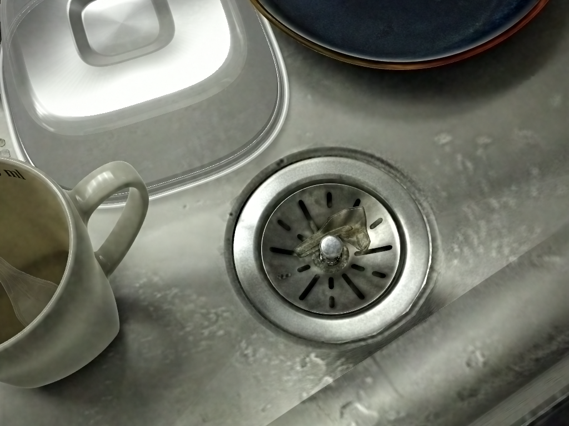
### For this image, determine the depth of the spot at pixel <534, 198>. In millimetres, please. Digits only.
389

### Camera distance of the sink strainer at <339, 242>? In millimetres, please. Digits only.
394

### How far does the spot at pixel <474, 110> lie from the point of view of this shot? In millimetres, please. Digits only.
415

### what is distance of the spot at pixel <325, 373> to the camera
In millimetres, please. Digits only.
358

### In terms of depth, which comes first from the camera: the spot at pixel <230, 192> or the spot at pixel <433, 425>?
spot at pixel <433, 425>

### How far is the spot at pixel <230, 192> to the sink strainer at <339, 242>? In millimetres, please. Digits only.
72

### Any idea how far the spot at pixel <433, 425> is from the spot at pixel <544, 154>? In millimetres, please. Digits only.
177

